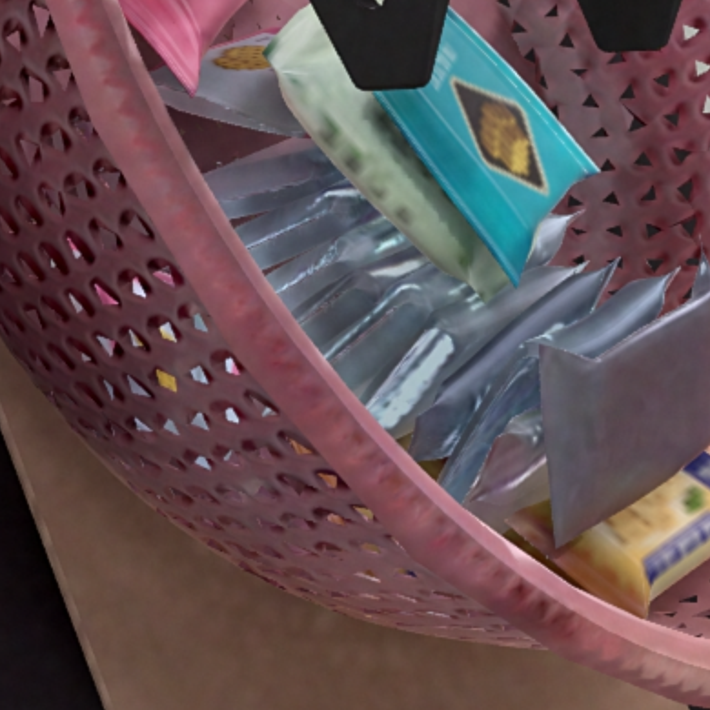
What's the depth of the yellow cracker packet at pixel column 628, row 570 in this frame?
Options: 2013 mm | 1170 mm
Answer: 1170 mm
Tell me the distance from the camera to the teal wafer packet at pixel column 532, row 152.
Options: 2574 mm | 1204 mm
Answer: 1204 mm
is the surface at column 113, row 117 further away than 1400 mm from cam
Options: No | Yes
Answer: No
How much greater is the camera distance to the surface at column 536, row 248 than to the surface at column 228, row 317?
Options: 415 mm | 207 mm
Answer: 207 mm
If you stretched a string from the teal wafer packet at pixel column 532, row 152 straight to the yellow cracker packet at pixel column 628, row 570, how long would it be?
Options: 216 mm | 115 mm
Answer: 115 mm
